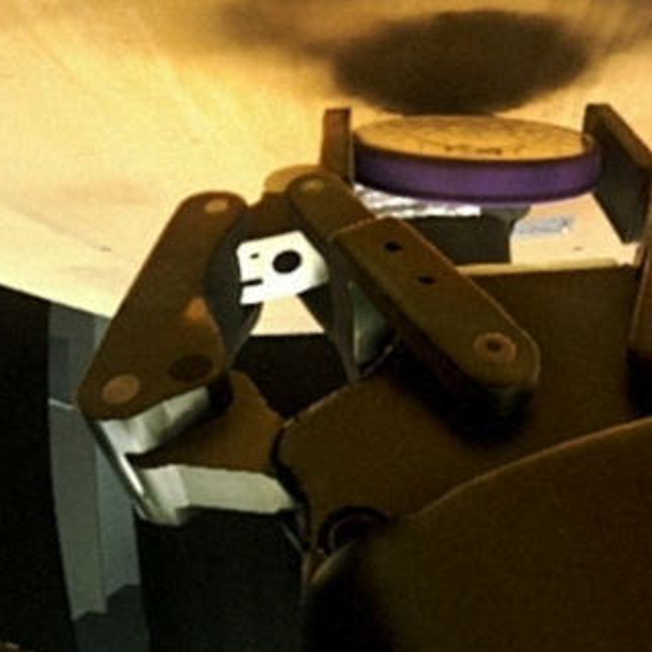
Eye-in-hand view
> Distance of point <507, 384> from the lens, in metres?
I'd estimate 0.076 metres.
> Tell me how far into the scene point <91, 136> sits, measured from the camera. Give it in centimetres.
I'd say 19.0 centimetres.
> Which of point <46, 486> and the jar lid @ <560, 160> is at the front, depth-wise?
It looks like the jar lid @ <560, 160> is nearer.
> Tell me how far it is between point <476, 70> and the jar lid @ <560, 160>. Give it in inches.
Approximately 1.8 inches.
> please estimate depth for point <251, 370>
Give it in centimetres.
Around 99.8 centimetres.
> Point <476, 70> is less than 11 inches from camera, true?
Yep
